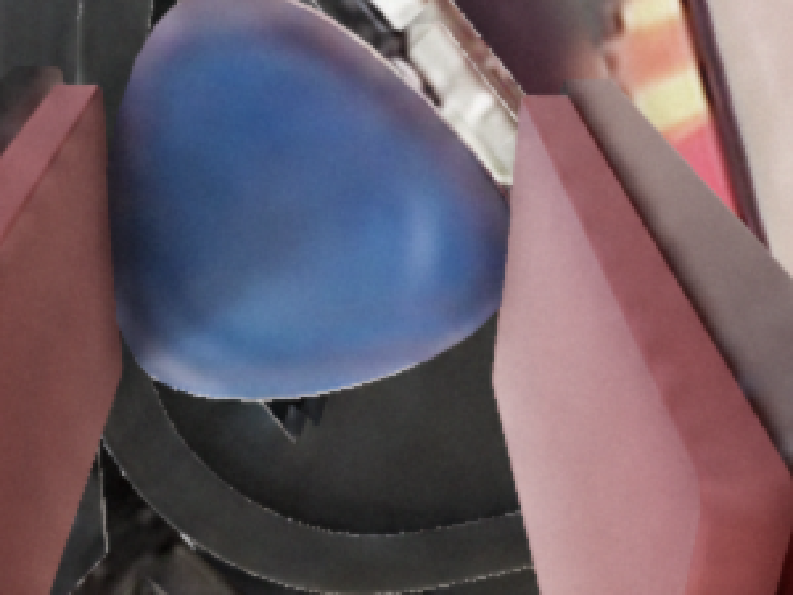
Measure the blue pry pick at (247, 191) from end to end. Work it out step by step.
Real span ≈ 2.8 cm
Edges: (108, 191), (504, 191)
Span in the image = 504 − 108 = 396 px
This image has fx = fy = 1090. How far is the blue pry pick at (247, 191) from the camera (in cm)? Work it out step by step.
Distance from the camera = focal length × real span ÷ span in the image = 1090 × 2.8 ÷ 396 = 7.7 cm
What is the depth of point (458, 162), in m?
0.074
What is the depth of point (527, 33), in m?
0.186
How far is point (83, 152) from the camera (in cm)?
6.8
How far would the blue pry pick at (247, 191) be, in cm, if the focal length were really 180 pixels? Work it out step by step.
Distance from the camera = focal length × real span ÷ span in the image = 180 × 2.8 ÷ 396 = 1.3 cm
